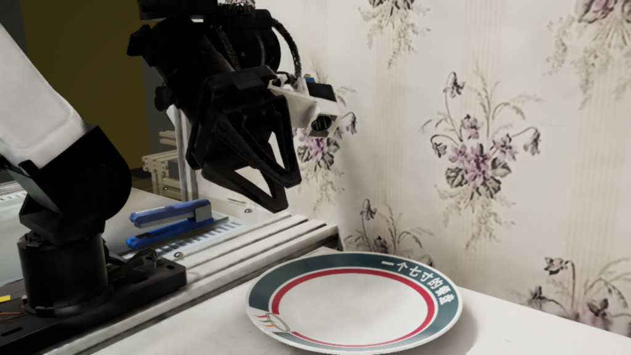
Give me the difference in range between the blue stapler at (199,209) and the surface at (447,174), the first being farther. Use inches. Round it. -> 4
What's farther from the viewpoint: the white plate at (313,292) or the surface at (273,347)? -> white plate at (313,292)
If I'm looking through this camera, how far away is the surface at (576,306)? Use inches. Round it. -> 20
